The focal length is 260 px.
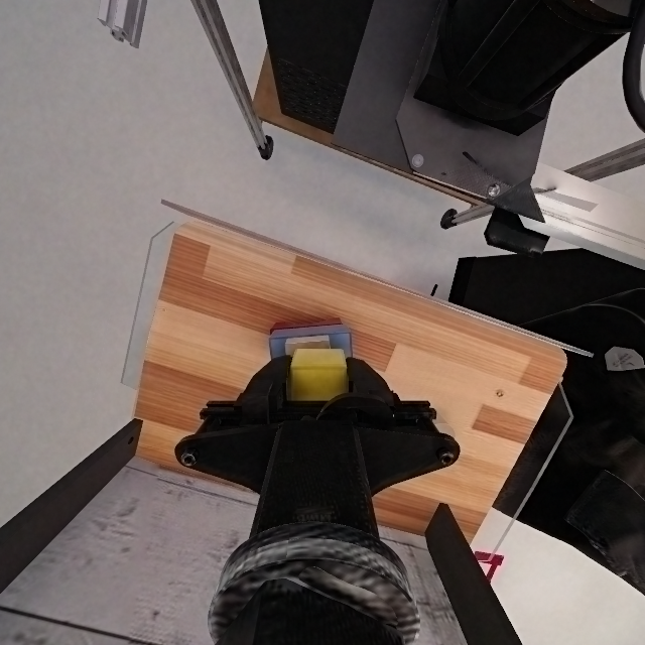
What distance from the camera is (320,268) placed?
234 mm

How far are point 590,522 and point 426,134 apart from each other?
0.44 metres

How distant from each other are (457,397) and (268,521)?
0.835ft

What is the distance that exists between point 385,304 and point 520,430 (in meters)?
0.20

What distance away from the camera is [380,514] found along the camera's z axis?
0.940ft

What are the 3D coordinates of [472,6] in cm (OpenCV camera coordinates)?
(7.9, -16.7, 13.9)

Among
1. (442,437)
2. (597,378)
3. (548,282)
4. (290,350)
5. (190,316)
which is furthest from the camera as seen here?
(548,282)

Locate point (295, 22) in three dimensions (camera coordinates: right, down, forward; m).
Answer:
(-0.033, -0.365, 0.319)

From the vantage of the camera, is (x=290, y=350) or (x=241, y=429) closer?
(x=241, y=429)

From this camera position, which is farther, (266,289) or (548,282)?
(548,282)

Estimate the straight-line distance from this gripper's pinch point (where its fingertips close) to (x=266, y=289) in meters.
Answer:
0.11

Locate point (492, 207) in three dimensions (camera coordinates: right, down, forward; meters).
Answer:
(0.339, -0.230, 0.522)

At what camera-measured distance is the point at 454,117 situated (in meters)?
0.20

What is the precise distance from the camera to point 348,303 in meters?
0.24

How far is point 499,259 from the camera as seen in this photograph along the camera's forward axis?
60.0cm

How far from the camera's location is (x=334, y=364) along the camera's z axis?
0.449ft

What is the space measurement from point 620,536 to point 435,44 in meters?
0.49

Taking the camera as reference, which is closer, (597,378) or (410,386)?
(410,386)

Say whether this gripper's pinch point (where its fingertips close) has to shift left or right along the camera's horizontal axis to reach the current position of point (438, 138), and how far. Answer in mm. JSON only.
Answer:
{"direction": "right", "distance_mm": 90}

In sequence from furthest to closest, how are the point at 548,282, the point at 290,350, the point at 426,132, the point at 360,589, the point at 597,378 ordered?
the point at 548,282
the point at 597,378
the point at 426,132
the point at 290,350
the point at 360,589

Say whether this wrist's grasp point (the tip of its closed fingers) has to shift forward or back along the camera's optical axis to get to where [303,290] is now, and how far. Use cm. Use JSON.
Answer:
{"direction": "forward", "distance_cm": 8.0}

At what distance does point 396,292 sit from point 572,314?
1.113ft

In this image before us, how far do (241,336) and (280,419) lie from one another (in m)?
0.14

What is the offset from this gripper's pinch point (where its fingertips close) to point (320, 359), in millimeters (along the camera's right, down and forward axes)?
(1, -10, -13)

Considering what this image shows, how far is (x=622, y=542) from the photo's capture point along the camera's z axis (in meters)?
0.28

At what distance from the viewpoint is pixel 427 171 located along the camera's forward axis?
203mm

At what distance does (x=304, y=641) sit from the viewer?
39mm
